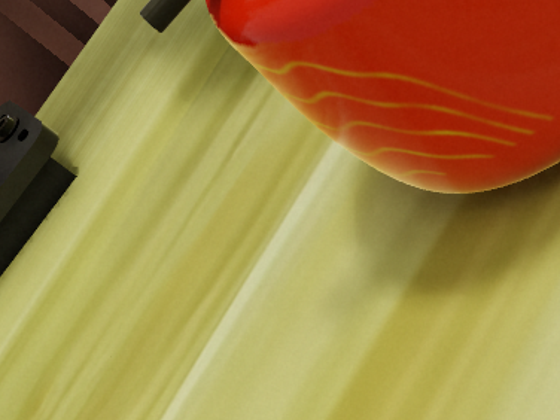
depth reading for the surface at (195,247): 56.0 cm
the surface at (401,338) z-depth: 44.0 cm
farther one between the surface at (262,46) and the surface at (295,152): the surface at (295,152)
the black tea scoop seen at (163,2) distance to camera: 42.5 cm
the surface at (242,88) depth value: 60.9 cm
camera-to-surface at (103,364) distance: 55.9 cm
